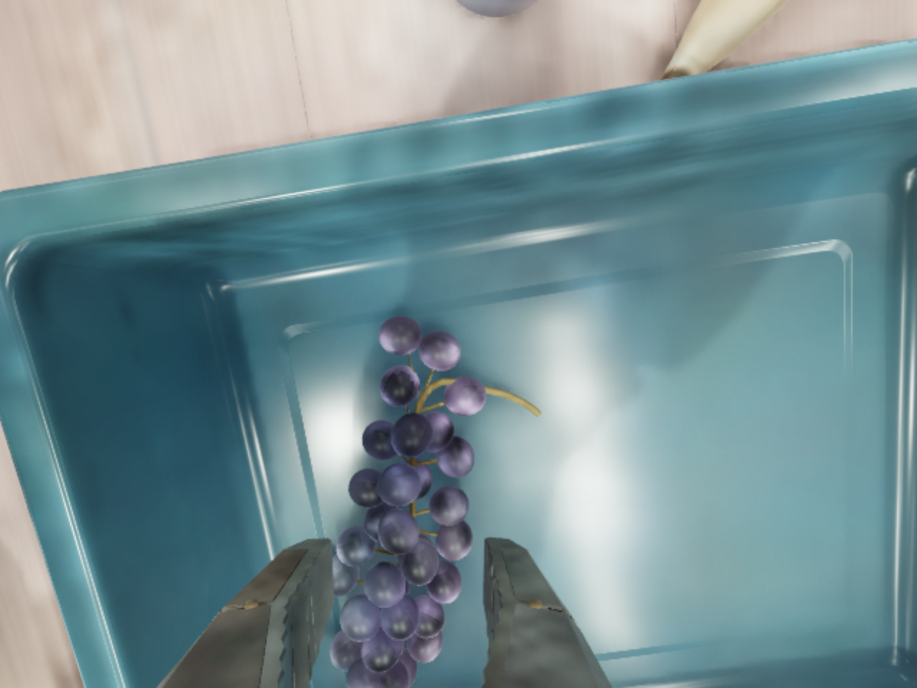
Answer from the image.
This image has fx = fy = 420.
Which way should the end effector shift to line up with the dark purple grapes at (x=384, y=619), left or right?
It's left for the dark purple grapes at (x=384, y=619).
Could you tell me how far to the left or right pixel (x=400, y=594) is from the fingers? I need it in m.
Estimate: 0.004 m to the left.
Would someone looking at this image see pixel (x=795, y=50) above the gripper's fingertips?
Yes.
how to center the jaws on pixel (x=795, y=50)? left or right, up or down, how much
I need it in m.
The move is 0.152 m to the right and 0.186 m up.
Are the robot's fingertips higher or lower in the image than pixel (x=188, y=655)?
In the image, the robot's fingertips appear higher than pixel (x=188, y=655).
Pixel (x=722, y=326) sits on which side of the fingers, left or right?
Easy: right.
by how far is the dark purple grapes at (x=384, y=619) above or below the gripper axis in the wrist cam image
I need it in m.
You need 0.038 m down.
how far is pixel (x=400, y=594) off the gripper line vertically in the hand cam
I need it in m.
Looks like 0.027 m down.
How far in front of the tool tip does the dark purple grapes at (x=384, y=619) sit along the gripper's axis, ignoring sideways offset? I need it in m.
Roughly 0.019 m.
